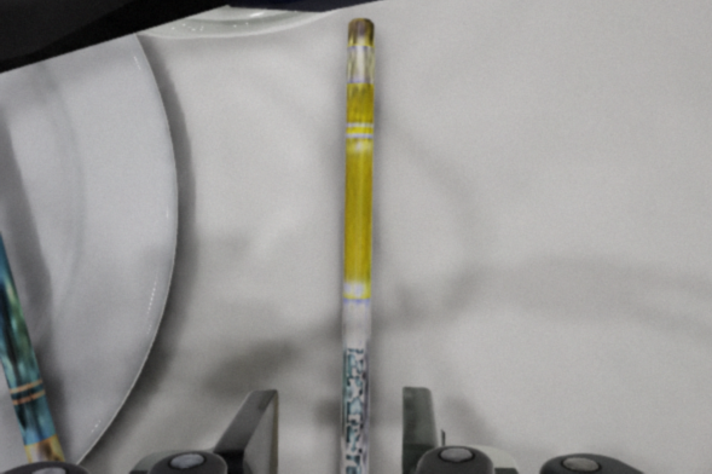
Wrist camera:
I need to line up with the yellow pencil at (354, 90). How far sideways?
right by 0.2 cm
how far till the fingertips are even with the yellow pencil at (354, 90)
2.4 cm
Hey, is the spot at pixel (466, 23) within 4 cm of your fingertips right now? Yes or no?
no
